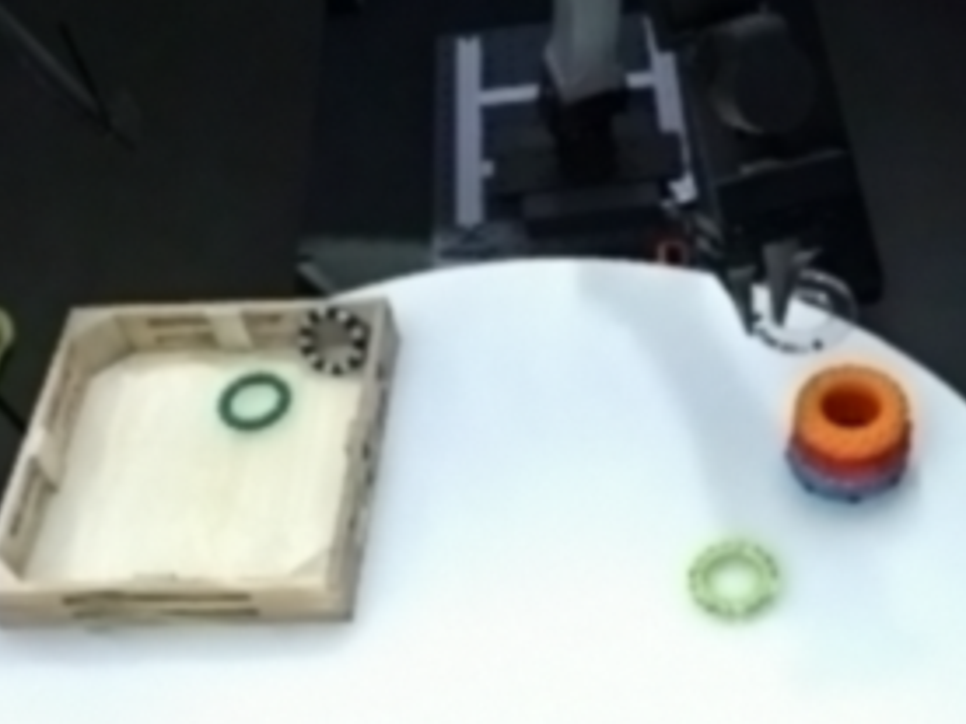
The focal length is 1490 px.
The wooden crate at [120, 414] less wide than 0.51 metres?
yep
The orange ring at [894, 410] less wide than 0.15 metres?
yep
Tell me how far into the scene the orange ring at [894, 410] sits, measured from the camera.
Depth: 1.14 metres.
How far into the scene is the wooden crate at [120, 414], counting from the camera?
About 1.29 metres from the camera.
